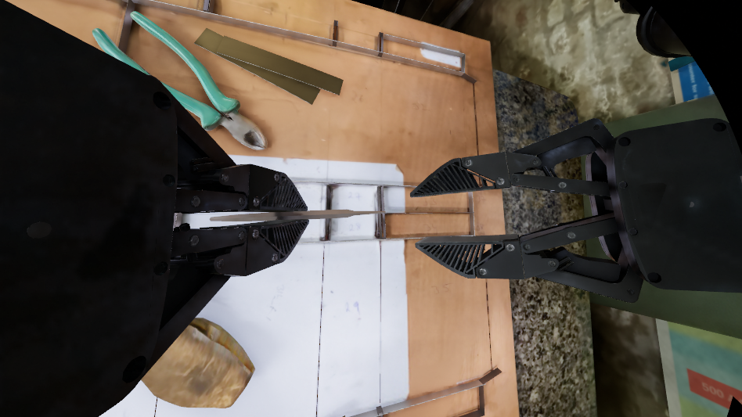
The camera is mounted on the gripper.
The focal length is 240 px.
How far does the hand have to reach forward to get level with the green handled pliers at (225, 105), in cm? Round it. Digits only.
=> 3
What lateral and vertical jog brings the TCP onto the line toward the green handled pliers at (225, 105), in cm? Round it.
=> 9 left, 11 up
